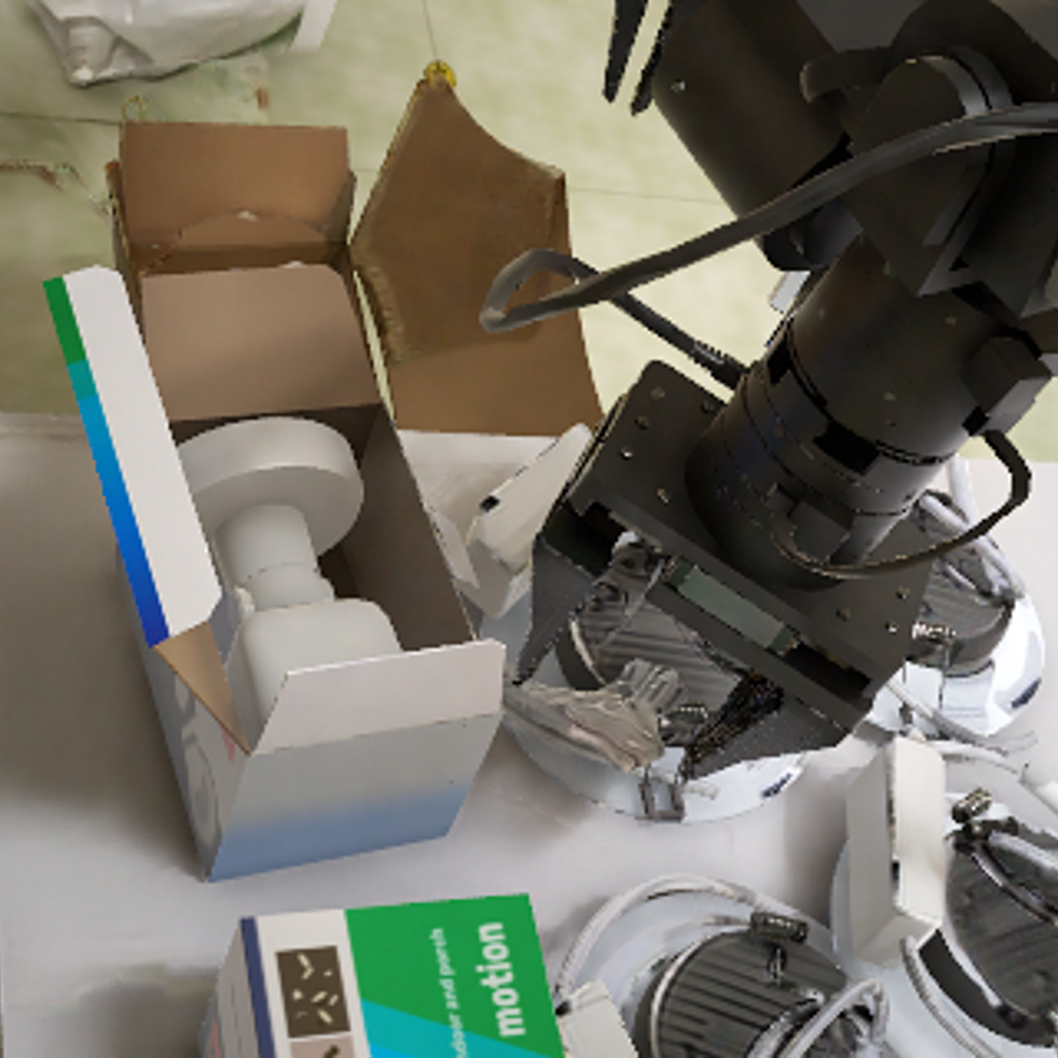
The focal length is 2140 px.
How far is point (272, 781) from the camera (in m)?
0.596
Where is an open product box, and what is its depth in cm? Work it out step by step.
Pixel: (368, 748)
Endpoints: (213, 271), (380, 849)
Span in the image = √((380 − 213)² + (849 − 271)²) = 602 px
Physical span ≈ 18.1 cm
Distance = focal length × physical span / span in the image = 2140 × 18.1 / 602 = 64.3 cm
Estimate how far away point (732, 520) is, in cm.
57.6
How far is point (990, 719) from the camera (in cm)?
76.4
